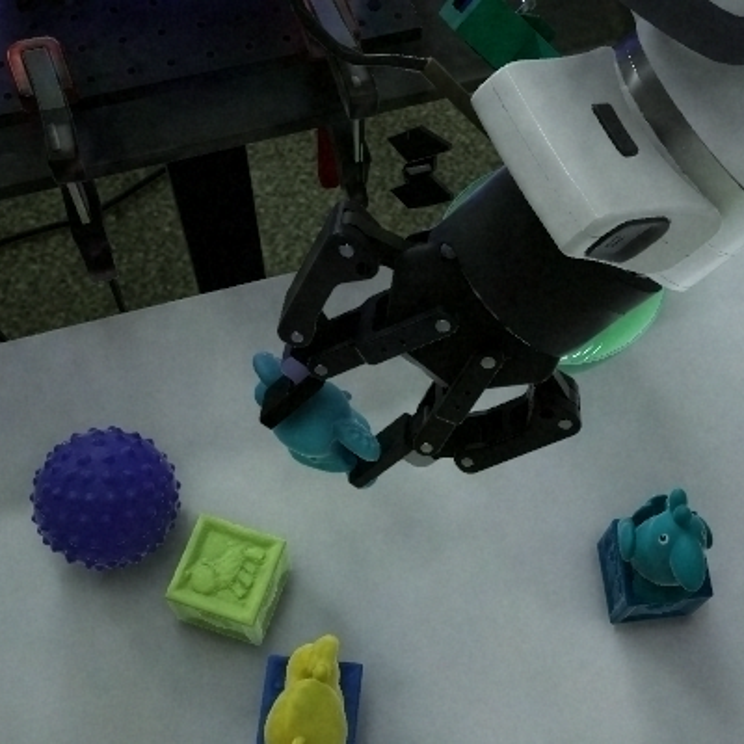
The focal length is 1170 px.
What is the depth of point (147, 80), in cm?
74.0
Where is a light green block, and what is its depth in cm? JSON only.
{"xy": [237, 571], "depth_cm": 67.9}
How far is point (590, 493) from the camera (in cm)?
77.7
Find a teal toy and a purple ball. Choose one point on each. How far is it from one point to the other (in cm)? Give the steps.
Teal toy: at (657, 555), depth: about 66.4 cm
Purple ball: at (108, 514), depth: about 66.3 cm
Difference in the image plane: about 31.2 cm
Depth difference = 66.4 - 66.3 = 0.1 cm
Straight-line distance = sqrt(difference in the image plane^2 + depth difference^2) = sqrt(31.2^2 + 0.1^2) = 31.2 cm
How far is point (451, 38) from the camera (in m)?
0.793
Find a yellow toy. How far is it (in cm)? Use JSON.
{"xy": [304, 713], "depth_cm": 57.5}
